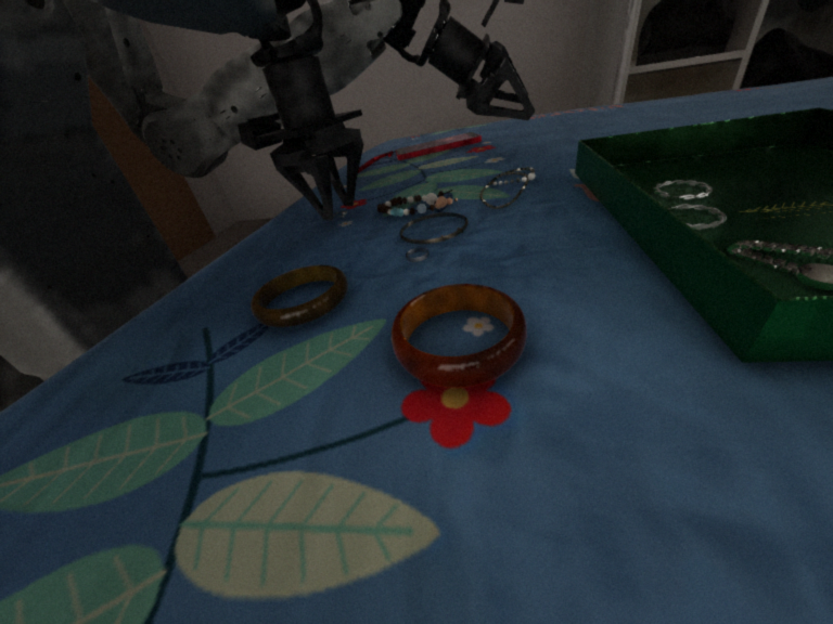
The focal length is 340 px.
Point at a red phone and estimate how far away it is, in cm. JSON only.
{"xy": [400, 152], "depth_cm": 65.9}
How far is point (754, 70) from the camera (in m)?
1.139
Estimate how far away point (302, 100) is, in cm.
33.4
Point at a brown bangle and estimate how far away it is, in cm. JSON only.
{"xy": [283, 320], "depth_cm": 23.0}
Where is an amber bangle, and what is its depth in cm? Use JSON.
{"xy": [446, 296], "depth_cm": 21.1}
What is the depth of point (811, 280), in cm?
18.0
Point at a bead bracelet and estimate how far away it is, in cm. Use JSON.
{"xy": [430, 200], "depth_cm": 39.5}
